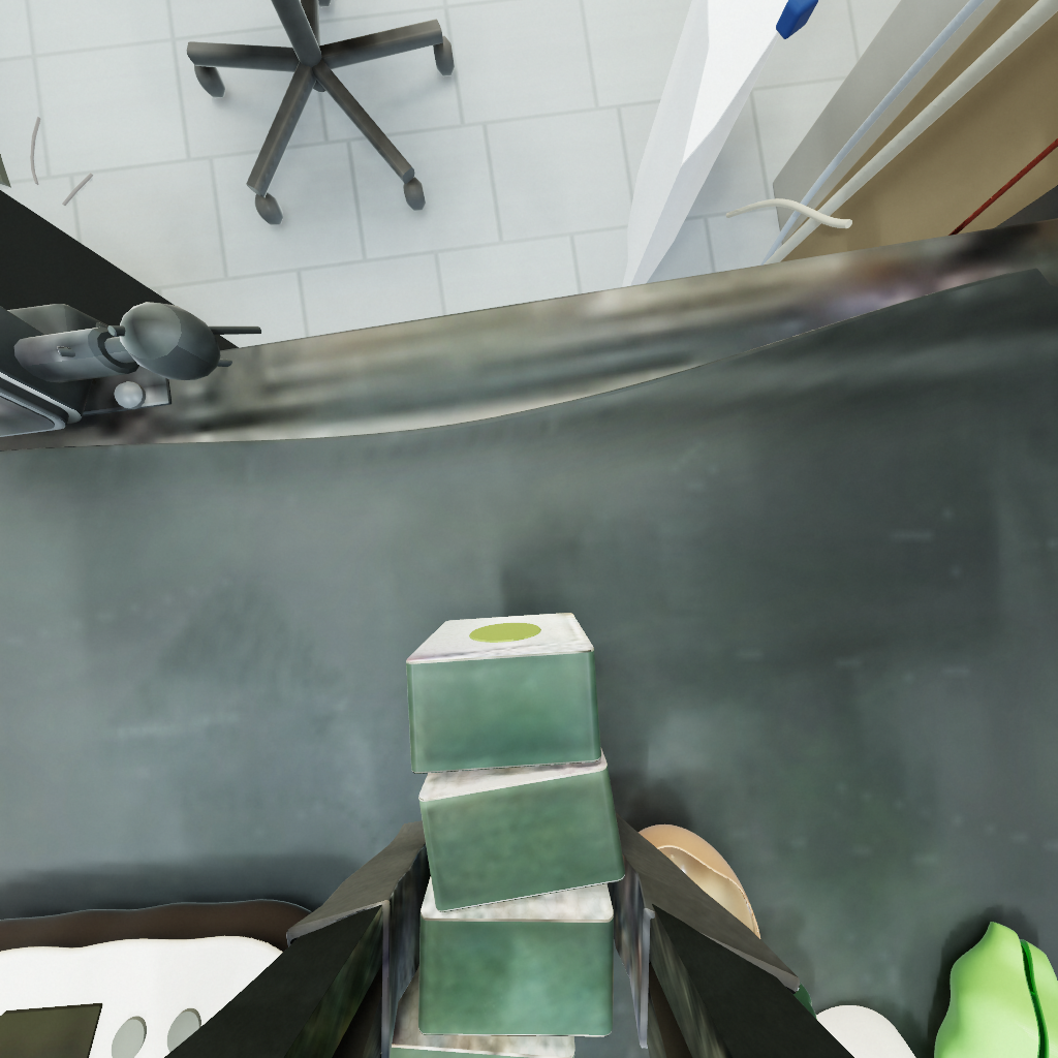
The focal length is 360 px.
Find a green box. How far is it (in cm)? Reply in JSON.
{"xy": [510, 683], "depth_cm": 6.9}
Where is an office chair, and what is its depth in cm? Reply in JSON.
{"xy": [305, 27], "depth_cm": 73.3}
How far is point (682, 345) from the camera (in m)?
0.135
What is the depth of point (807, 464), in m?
0.134
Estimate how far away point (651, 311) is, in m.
0.135
